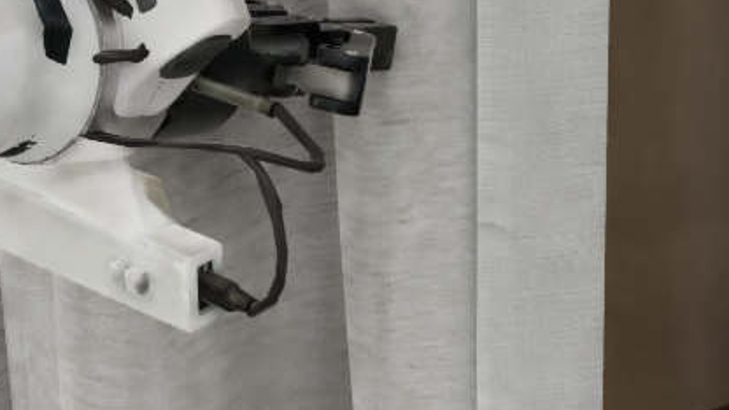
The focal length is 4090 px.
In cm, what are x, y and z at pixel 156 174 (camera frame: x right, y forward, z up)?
(-9.7, 190.3, 1.4)

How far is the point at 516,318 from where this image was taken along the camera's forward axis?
75.74 inches

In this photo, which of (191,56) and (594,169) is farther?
(594,169)

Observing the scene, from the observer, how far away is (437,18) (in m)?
1.856

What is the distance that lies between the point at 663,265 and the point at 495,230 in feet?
6.406

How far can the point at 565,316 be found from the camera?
1929 mm

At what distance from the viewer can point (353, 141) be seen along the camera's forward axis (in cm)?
189.9

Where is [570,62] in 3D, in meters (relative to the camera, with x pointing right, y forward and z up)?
(0.094, 1.869, 0.065)

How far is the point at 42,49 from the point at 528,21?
294 mm

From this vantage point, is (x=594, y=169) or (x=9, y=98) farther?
(x=594, y=169)

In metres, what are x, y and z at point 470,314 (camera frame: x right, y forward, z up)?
(0.050, 1.926, -0.052)

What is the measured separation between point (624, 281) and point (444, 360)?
1.905 metres

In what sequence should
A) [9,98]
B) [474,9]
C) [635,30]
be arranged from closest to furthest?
[9,98]
[474,9]
[635,30]

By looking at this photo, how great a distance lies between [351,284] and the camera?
194.0 cm

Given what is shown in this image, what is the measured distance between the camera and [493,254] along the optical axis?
1.907 metres

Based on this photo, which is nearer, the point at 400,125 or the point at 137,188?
the point at 137,188

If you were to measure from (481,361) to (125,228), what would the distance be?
0.900 ft

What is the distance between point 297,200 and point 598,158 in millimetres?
165

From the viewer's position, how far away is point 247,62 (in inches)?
68.62

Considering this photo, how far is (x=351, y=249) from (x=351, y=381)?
0.258ft

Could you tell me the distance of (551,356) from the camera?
1937 millimetres

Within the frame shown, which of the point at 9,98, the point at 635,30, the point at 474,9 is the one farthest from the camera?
the point at 635,30

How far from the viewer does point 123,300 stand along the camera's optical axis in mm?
1734
